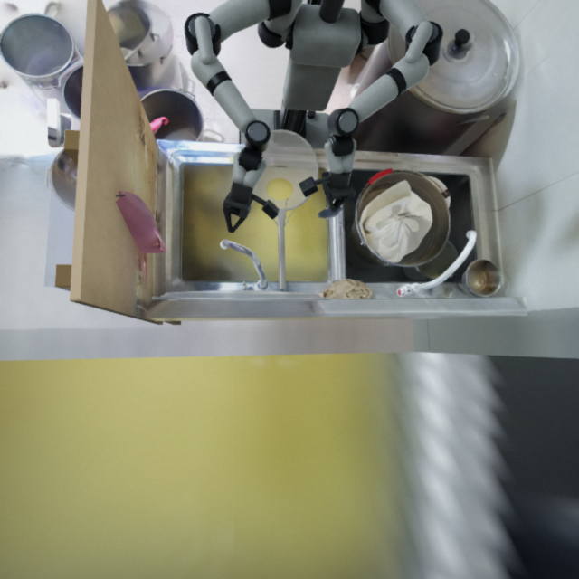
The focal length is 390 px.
How much is the distance from the sink basin at (227, 164) to the spot at pixel (403, 178)? (Unit: metres)
Answer: 0.60 m
Depth comparison between the white tap spout at (448, 273) and the small steel cup at (485, 276): which is farther?
Answer: the small steel cup
Need depth of the sink basin at (227, 164) from the camera. (Unit: metres)
Answer: 1.34 m
Tell which is farther away: the spot at pixel (403, 178) or the spot at pixel (55, 63).
Answer: the spot at pixel (55, 63)
